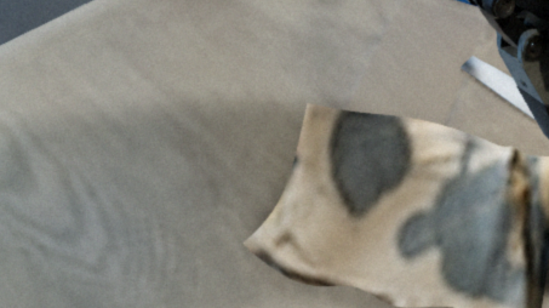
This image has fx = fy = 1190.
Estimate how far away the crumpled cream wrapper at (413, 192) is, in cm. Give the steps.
True size ≈ 10.1 cm
Edge pixels: (387, 302), (430, 122)
Apparent size = √((430 - 387)² + (302 - 122)²) = 185 px
Depth = focal length · true size / apparent size = 1190 · 10.1 / 185 = 65.0 cm
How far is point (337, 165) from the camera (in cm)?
65.9
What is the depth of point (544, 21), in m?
0.453
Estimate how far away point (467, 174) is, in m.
0.655
